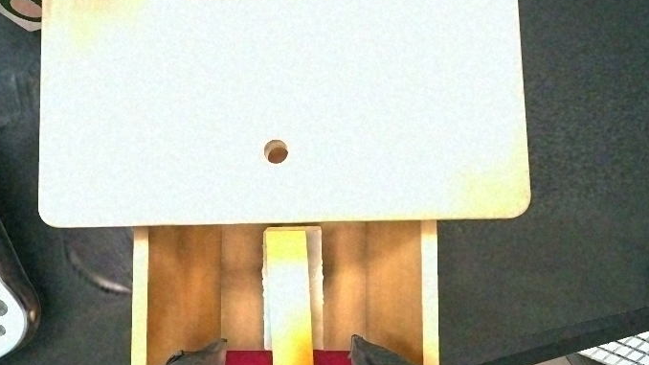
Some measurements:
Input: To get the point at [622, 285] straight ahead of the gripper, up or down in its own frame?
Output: down
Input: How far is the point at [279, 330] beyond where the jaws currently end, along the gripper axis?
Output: 3.8 cm
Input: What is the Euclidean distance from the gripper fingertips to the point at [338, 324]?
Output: 8.2 cm
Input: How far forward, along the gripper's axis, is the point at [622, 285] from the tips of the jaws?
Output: 8.3 cm
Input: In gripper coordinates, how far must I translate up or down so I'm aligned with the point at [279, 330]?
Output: down 2.0 cm
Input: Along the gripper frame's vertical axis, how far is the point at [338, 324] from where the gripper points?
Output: down 3.6 cm
